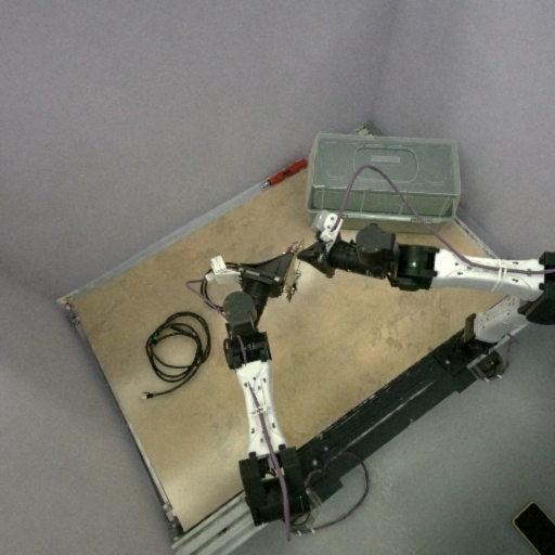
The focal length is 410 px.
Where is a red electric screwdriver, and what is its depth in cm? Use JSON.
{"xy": [275, 180], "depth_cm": 136.6}
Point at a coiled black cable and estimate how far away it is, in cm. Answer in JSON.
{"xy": [190, 314], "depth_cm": 119.1}
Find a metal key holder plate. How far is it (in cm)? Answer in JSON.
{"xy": [289, 289], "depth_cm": 102.4}
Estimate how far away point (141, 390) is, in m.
1.123
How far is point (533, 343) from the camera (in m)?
1.124
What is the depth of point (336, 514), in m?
0.987
